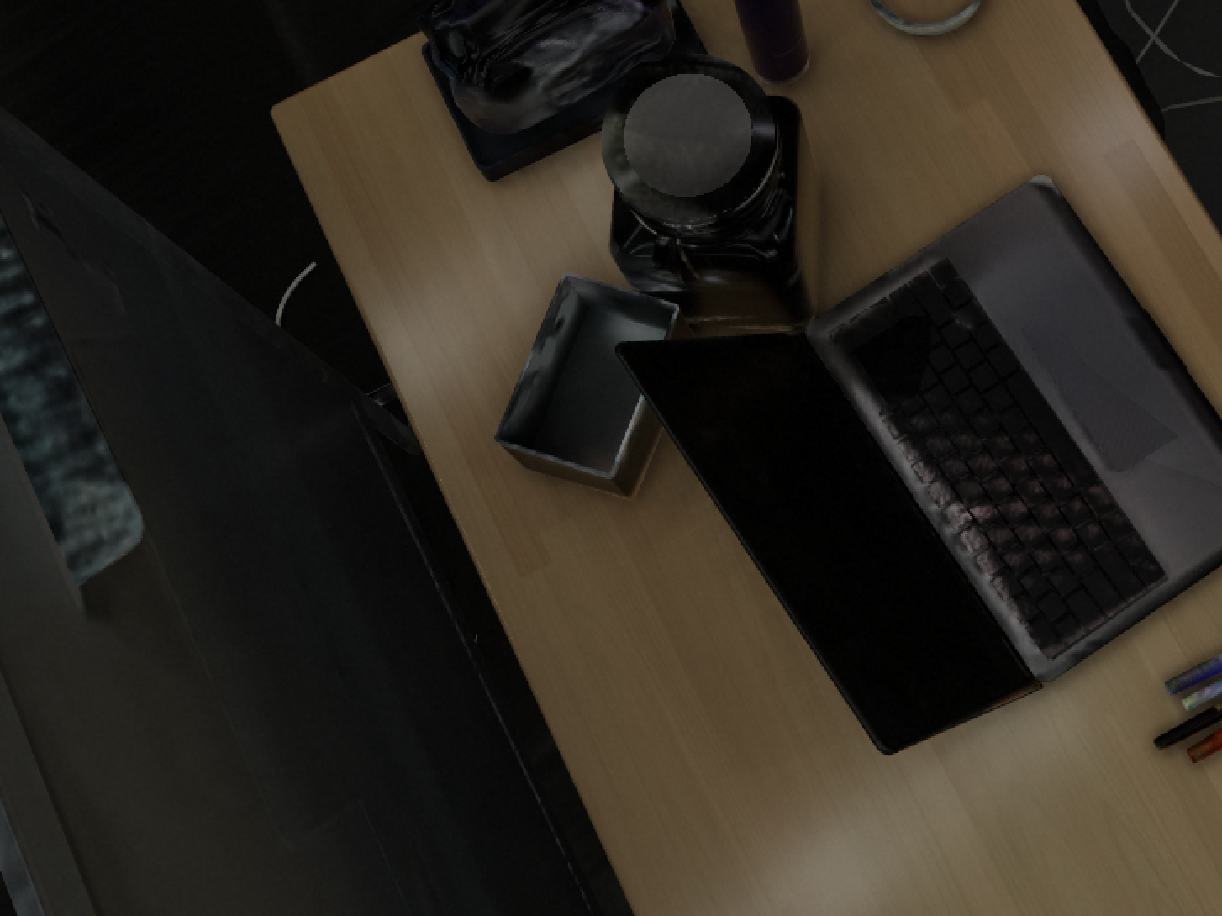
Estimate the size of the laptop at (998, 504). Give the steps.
Physical span ≈ 31.4 cm
Opposite edges: (857, 291), (1095, 651)
Apparent span = √((1095 - 857)² + (651 - 291)²) = 432 px
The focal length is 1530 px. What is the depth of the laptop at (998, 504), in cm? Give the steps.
Depth = focal length · physical span / apparent span = 1530 · 31.4 / 432 = 111.2 cm
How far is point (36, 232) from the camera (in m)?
1.106
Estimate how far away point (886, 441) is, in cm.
110.6
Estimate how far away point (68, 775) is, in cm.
76.4
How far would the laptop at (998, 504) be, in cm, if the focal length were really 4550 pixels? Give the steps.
Depth = focal length · physical span / apparent span = 4550 · 31.4 / 432 = 330.7 cm
